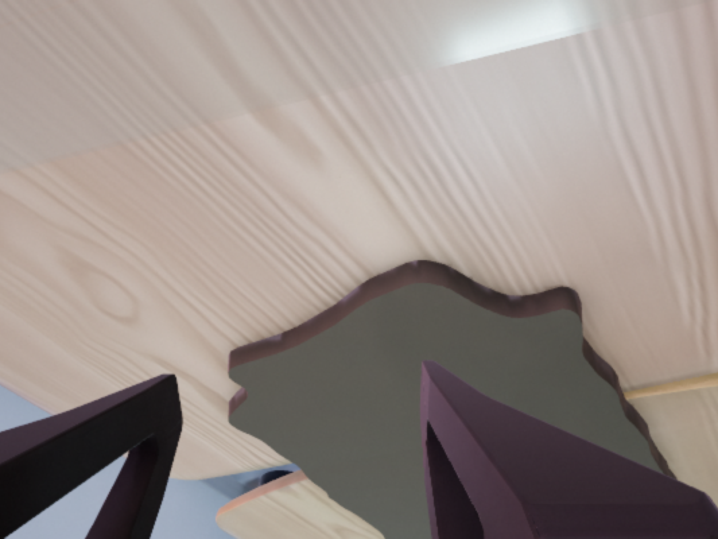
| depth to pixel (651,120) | 20.1cm |
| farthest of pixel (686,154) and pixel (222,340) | Pixel (222,340) |
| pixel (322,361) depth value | 31.5cm |
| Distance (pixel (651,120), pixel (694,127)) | 1.6cm |
